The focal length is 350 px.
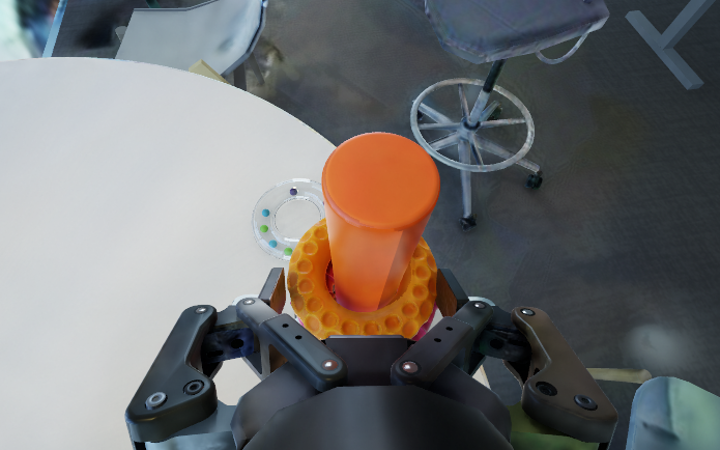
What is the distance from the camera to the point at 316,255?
20.2 cm

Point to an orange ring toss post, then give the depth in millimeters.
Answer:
(381,204), 111 millimeters

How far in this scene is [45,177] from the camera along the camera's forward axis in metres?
0.341

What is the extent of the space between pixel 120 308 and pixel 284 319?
230mm

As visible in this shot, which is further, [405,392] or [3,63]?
[3,63]

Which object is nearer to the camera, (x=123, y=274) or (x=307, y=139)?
(x=123, y=274)

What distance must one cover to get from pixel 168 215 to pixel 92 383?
14.8 centimetres

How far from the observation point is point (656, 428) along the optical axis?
0.802m

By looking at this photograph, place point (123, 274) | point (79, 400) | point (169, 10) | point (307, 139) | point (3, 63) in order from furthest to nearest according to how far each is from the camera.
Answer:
point (169, 10) → point (3, 63) → point (307, 139) → point (123, 274) → point (79, 400)

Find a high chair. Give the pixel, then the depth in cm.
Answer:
[535, 20], 99.9 cm

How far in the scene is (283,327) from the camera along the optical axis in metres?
0.129

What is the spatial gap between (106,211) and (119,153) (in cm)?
6.8

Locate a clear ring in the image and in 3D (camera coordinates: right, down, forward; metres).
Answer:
(265, 240), at (-0.080, 0.013, 0.294)

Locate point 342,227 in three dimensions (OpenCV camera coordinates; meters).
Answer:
(-0.006, 0.001, 0.117)

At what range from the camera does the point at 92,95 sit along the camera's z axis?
0.394 m

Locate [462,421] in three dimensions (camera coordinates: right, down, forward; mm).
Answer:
(22, 42, 74)

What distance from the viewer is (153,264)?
0.993ft

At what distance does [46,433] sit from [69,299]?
0.328 ft

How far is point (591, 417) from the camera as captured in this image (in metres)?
0.099

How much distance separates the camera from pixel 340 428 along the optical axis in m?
0.067
